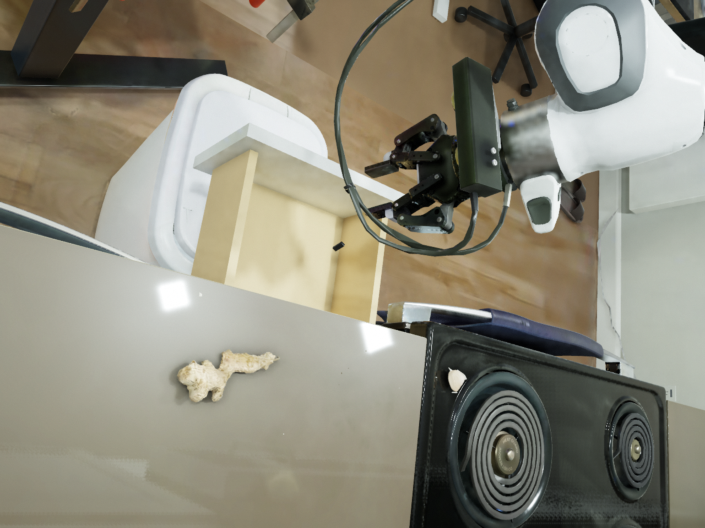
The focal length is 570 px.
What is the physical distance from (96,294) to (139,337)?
0.06 meters

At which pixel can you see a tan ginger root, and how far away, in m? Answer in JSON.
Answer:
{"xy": [241, 363], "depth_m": 0.592}

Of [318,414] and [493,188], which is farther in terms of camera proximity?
[318,414]

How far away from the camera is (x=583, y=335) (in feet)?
3.82

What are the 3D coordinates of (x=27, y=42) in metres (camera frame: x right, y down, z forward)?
(-0.650, -0.445, 1.134)

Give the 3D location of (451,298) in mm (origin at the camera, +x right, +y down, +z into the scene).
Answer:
(386, 134, 2209)

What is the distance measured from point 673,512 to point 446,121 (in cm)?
161.3

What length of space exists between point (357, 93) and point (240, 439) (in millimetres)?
1642

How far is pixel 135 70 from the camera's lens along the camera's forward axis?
1.42 meters

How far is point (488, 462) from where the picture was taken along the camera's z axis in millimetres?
824

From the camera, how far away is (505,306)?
2422 mm

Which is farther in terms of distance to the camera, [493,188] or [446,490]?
[446,490]

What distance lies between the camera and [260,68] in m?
1.77

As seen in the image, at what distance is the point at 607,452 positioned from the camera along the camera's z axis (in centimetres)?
105.7

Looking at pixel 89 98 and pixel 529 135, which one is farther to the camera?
pixel 89 98

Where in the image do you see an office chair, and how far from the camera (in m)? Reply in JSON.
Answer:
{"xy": [497, 78], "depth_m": 2.449}

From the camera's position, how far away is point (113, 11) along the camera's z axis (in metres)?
1.50

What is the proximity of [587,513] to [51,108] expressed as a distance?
1455mm

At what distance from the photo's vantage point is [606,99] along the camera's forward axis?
495mm
